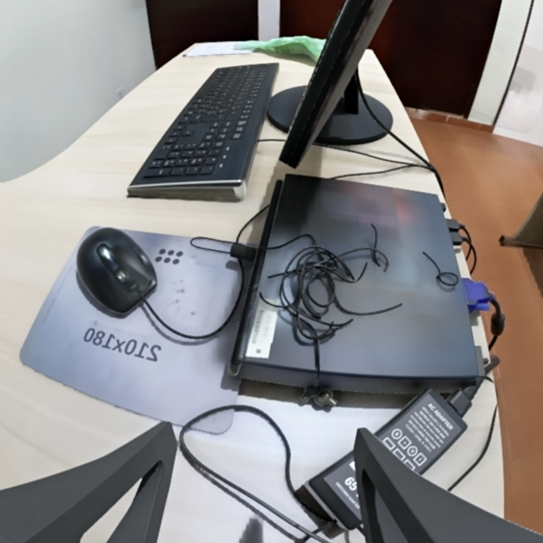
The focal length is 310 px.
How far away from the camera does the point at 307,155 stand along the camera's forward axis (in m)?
0.387

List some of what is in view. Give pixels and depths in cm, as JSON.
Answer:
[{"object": "dark grey cable", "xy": [308, 533], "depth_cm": 14.1}, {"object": "blue video cable plug", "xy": [477, 294], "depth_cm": 23.0}, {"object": "black mouse", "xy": [111, 261], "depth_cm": 24.9}, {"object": "black keyboard", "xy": [207, 140], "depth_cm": 38.2}, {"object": "black monitor", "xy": [360, 122], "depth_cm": 41.5}]

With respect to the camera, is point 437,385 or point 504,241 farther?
point 504,241

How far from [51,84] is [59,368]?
1457 millimetres

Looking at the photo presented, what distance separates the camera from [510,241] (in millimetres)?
1176

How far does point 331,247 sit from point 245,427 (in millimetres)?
158

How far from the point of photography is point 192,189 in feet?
1.085

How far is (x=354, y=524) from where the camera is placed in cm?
13.9

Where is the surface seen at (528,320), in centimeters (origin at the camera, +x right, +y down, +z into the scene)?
(108.0, 25.5, 98.0)

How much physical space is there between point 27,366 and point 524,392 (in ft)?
4.444

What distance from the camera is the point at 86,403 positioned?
20.8 centimetres

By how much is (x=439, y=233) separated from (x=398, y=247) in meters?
0.051

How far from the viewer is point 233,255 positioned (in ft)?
0.891

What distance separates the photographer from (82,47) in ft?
3.498

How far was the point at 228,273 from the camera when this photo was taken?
0.912ft

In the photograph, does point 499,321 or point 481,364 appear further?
point 499,321

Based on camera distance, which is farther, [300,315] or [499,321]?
[499,321]

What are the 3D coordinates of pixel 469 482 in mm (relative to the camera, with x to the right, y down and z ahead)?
(144, 169, 163)
